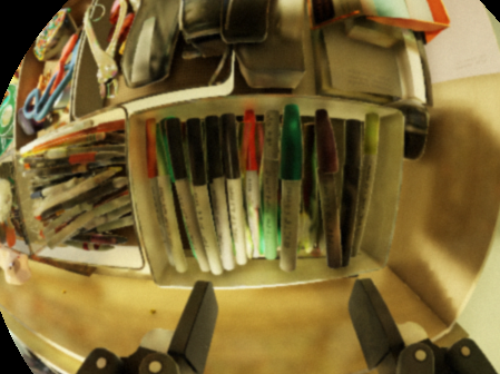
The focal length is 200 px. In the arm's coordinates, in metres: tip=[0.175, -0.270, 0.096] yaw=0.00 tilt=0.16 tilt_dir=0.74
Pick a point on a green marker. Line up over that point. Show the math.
Green marker: pixel (291, 194)
Spot straight below the gripper: (267, 219)
Offset right in the picture ≈ 0.015 m
Offset up in the picture ≈ 0.028 m
Picture right, in the arm's axes = (cos(yaw), sin(yaw)) = (cos(0.00), sin(0.00)) = (1.000, 0.000)
Picture up, in the arm's axes = (-sin(yaw), cos(yaw)) = (0.000, 1.000)
Move = offset right · picture right + offset up · picture up = 0.015 · (1.000, 0.000) + 0.028 · (0.000, 1.000) = (0.015, 0.028) m
Goal = tip + move = (0.175, -0.270) + (0.015, 0.028) = (0.190, -0.242) m
Distance to move = √(0.015² + 0.028²) = 0.032 m
Lined up before the move (within 0.02 m)? 0.032 ≥ 0.02, so no
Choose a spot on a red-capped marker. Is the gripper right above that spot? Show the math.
Red-capped marker: pixel (250, 170)
Spot straight below the gripper: (267, 219)
Offset right in the picture ≈ -0.015 m
Offset up in the picture ≈ 0.043 m
Picture right, in the arm's axes = (cos(yaw), sin(yaw)) = (cos(0.00), sin(0.00)) = (1.000, 0.000)
Picture up, in the arm's axes = (-sin(yaw), cos(yaw)) = (0.000, 1.000)
Move = offset right · picture right + offset up · picture up = -0.015 · (1.000, 0.000) + 0.043 · (0.000, 1.000) = (-0.015, 0.043) m
Goal = tip + move = (0.175, -0.270) + (-0.015, 0.043) = (0.160, -0.227) m
Distance to move = √((-0.015)² + 0.043²) = 0.046 m
Lined up (within 0.02 m)? 0.046 ≥ 0.02, so no
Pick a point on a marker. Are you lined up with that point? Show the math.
Marker: pixel (332, 226)
Spot straight below the gripper: (267, 219)
Offset right in the picture ≈ 0.051 m
Offset up in the picture ≈ 0.001 m
Picture right, in the arm's axes = (cos(yaw), sin(yaw)) = (cos(0.00), sin(0.00)) = (1.000, 0.000)
Picture up, in the arm's axes = (-sin(yaw), cos(yaw)) = (0.000, 1.000)
Move = offset right · picture right + offset up · picture up = 0.051 · (1.000, 0.000) + 0.001 · (0.000, 1.000) = (0.051, 0.001) m
Goal = tip + move = (0.175, -0.270) + (0.051, 0.001) = (0.226, -0.269) m
Distance to move = √(0.051² + 0.001²) = 0.051 m
Lined up (within 0.02 m)? 0.051 ≥ 0.02, so no
